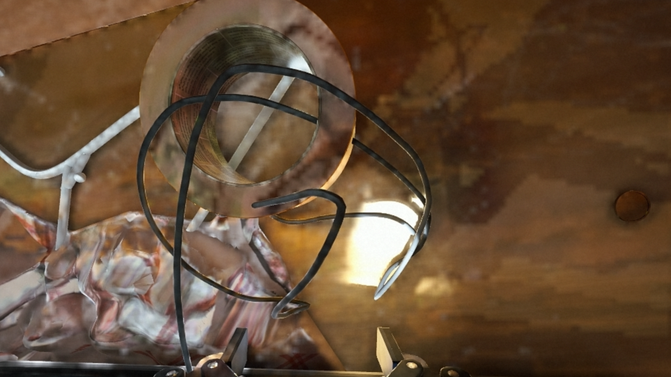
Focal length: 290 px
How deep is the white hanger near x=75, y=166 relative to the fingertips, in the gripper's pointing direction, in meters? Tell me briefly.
Close to 0.027 m.
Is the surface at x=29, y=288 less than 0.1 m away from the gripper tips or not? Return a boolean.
False
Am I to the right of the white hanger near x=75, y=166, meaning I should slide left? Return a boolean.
True
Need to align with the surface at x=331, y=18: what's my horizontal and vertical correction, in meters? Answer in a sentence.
Slide 0.012 m to the right and 0.209 m up.
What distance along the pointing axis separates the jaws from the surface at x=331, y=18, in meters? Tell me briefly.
Roughly 0.010 m ahead of the tips.
